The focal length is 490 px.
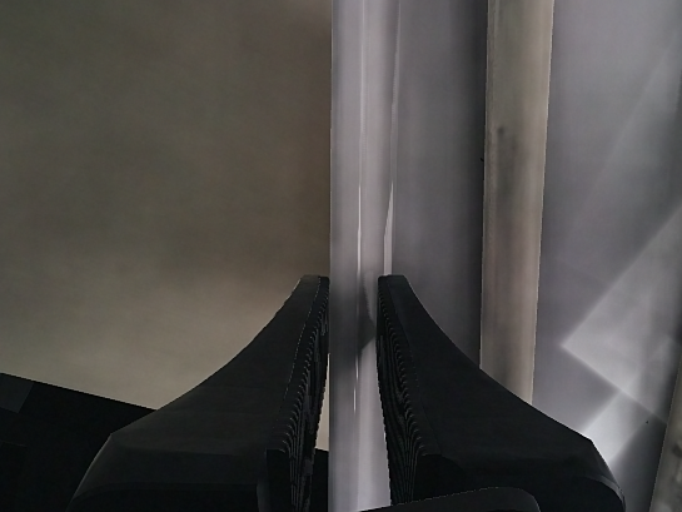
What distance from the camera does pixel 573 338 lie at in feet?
0.50

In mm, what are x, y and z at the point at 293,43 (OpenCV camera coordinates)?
(-23, -102, 233)

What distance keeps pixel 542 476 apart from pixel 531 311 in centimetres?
7.7

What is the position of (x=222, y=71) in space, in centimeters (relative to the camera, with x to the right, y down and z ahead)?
(-5.5, -8.6, 22.9)

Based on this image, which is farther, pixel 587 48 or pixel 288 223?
pixel 288 223

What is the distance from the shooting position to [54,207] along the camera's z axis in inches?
8.99

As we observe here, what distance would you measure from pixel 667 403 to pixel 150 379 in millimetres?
233

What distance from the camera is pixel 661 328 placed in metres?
0.16

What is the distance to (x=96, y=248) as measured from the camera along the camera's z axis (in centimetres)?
23.7

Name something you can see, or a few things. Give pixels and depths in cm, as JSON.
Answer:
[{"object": "wooden drumstick", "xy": [517, 110], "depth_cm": 11.1}]

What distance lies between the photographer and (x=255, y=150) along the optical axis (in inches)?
9.51

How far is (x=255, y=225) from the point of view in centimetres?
25.1

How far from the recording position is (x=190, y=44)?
0.22 meters

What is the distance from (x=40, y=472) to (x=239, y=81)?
0.30 meters

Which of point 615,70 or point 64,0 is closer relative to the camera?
point 615,70

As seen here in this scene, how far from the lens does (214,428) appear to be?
6.5cm

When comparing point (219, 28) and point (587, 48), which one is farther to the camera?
point (219, 28)
